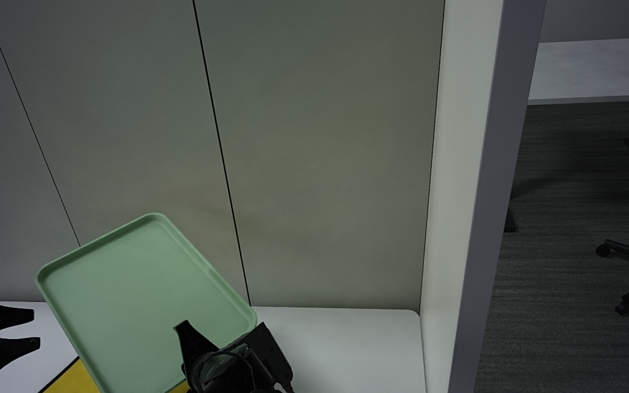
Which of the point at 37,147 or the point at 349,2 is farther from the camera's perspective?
the point at 37,147

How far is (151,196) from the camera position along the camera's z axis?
111.6cm

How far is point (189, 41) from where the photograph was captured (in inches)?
35.90

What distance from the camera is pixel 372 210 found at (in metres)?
1.081

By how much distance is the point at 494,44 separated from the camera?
0.479m

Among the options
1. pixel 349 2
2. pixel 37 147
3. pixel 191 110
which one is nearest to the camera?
pixel 349 2

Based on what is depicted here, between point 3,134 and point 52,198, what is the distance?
0.166 m

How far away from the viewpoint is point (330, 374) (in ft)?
3.564

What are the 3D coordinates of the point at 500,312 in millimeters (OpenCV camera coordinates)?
(778, 485, 2169)

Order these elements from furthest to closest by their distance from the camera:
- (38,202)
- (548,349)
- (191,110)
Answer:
(548,349)
(38,202)
(191,110)

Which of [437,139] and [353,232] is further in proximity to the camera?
[353,232]

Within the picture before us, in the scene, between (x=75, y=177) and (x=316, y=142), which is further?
(x=75, y=177)

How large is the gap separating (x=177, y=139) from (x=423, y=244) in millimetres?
560

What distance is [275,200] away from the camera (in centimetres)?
108.9

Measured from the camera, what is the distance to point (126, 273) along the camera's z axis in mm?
955

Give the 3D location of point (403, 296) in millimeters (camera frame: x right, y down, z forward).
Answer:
(209, 233, 1211)

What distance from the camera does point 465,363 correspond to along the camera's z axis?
0.718 m

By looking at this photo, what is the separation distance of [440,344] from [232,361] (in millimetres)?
403

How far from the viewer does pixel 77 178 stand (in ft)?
3.662

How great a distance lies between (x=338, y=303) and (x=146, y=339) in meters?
0.514

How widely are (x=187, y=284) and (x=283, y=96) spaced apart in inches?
15.15

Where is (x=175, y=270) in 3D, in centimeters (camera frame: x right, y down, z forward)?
(-25.7, 13.7, 96.2)

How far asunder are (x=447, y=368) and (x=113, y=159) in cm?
76.2
